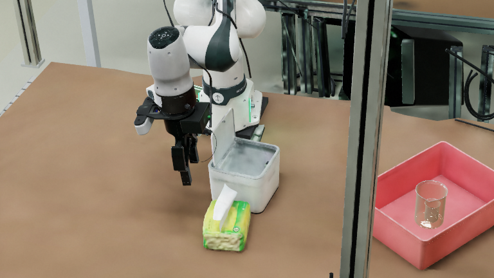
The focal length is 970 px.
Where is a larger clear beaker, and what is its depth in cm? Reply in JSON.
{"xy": [435, 218], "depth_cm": 234.4}
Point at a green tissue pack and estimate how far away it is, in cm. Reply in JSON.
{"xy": [234, 229], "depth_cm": 231.4}
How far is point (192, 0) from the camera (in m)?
2.53
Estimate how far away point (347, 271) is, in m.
1.57
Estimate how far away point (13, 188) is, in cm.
256.2
